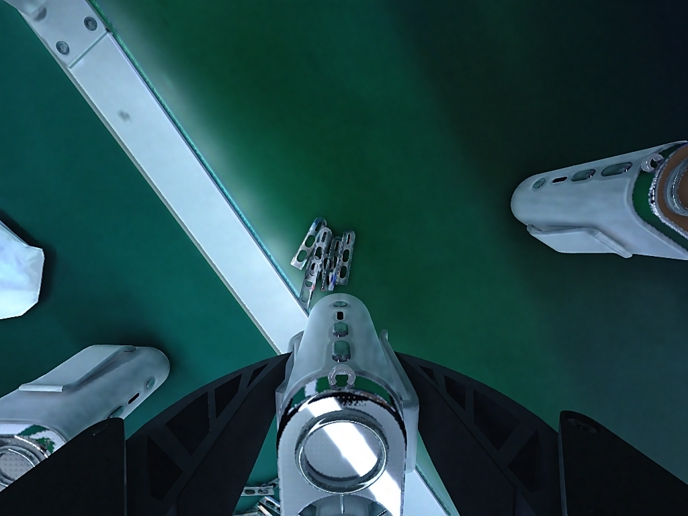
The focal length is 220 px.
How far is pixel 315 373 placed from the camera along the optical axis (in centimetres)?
6.4

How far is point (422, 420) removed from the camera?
79mm

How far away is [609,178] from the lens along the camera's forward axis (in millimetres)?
107

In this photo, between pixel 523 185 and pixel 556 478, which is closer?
pixel 556 478

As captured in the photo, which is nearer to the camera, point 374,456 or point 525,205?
point 374,456

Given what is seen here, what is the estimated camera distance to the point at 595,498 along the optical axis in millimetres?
35

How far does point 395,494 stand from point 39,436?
7.16 inches

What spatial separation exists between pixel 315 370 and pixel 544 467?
57mm

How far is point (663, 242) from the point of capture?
10.6 cm

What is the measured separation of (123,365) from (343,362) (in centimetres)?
19.6

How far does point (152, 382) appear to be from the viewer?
171 mm

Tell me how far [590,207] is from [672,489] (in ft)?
0.42

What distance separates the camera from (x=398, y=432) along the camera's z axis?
0.06 m

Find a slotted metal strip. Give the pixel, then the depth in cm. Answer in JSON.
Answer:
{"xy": [295, 262], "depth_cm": 17.5}

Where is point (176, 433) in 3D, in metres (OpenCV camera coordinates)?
(-0.047, 0.049, 0.061)

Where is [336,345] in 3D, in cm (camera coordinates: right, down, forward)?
(-0.3, 2.9, 7.3)

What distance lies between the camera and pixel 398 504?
0.207ft
